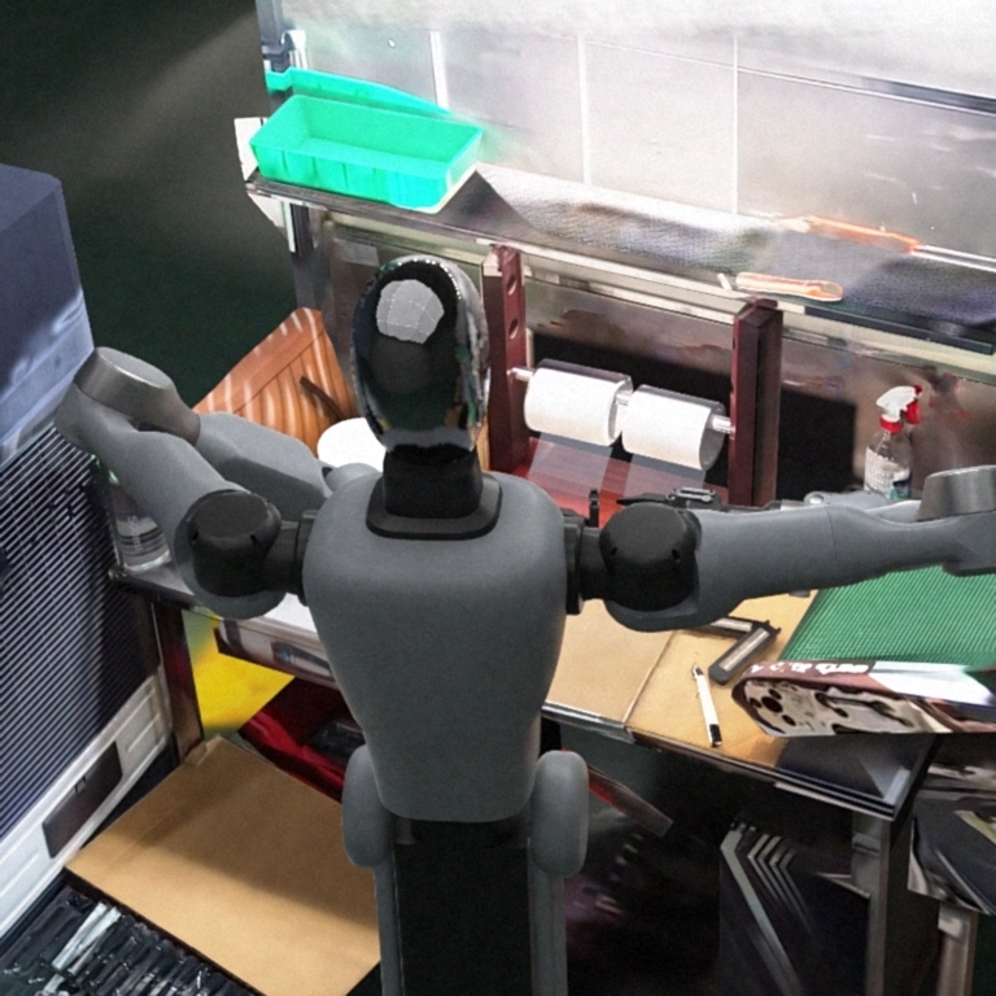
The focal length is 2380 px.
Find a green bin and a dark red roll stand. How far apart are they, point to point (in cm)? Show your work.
Green bin: pixel (371, 166), depth: about 326.1 cm
Dark red roll stand: pixel (751, 383), depth: about 311.5 cm
Gap across the image: about 59.0 cm
Depth gap = 326.1 - 311.5 = 14.6 cm
Straight-line distance = sqrt(gap across the image^2 + depth gap^2) = sqrt(59.0^2 + 14.6^2) = 60.8 cm
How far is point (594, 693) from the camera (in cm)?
310.1
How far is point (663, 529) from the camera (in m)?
2.445
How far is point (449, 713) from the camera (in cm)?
247.8
